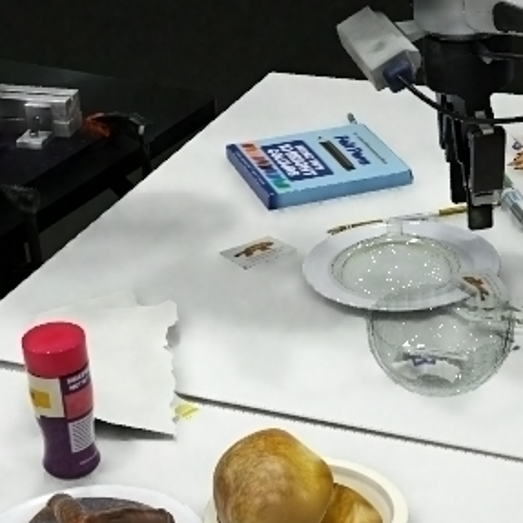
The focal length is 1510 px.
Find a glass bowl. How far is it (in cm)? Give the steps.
Location: (405, 312)
Edges: (368, 339), (513, 339)
Apparent span = 513 − 368 = 145 px
Physical span ≈ 12.0 cm
Distance from the camera = focal length × physical span ÷ apparent span = 1510 × 12.0 ÷ 145 = 125.0 cm
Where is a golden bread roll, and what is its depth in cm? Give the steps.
Location: (281, 491)
Edges: (218, 520), (324, 459)
Apparent span = √((324 − 218)² + (520 − 459)²) = 122 px
Physical span ≈ 8.9 cm
Distance from the camera = focal length × physical span ÷ apparent span = 1510 × 8.9 ÷ 122 = 110.2 cm
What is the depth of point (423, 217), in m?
1.565
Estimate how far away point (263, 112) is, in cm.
186.2
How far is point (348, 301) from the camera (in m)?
1.402
